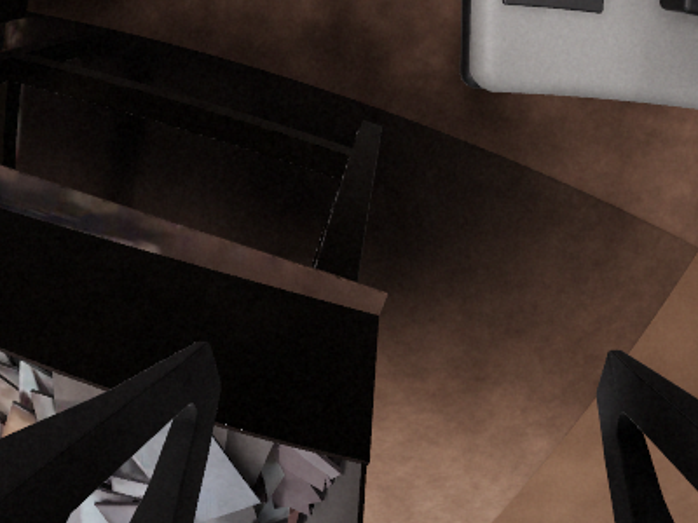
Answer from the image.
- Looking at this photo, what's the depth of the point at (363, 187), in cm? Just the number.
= 67.5
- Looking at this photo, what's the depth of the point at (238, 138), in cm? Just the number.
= 76.3
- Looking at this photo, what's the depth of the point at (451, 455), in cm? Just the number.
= 137.5
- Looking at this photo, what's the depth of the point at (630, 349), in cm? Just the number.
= 115.7
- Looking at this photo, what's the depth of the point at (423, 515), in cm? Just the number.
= 152.1
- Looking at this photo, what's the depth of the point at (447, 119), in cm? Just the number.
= 95.1
